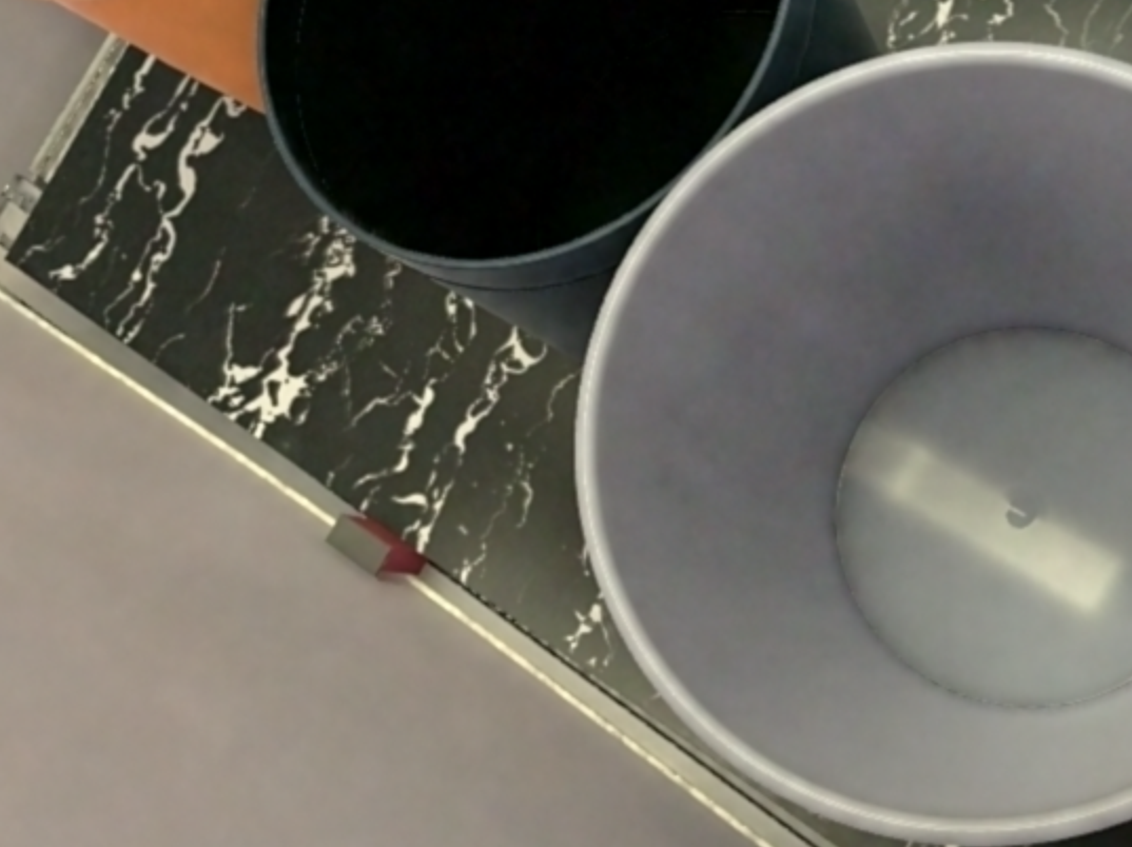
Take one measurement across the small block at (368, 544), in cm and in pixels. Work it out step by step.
True size: about 5.4 cm
Edge pixels: (335, 521), (411, 575)
Apparent size = sqrt((411 - 335)^2 + (575 - 521)^2) = 93 px
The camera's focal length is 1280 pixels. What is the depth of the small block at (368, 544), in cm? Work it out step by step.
Distance from the camera = focal length * true size / apparent size = 1280 * 5.4 / 93 = 74.3 cm
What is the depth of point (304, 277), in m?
0.800
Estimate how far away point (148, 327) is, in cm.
83.1
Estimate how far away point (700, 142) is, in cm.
71.4
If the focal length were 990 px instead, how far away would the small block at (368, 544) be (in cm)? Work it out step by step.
Distance from the camera = focal length * true size / apparent size = 990 * 5.4 / 93 = 57.5 cm
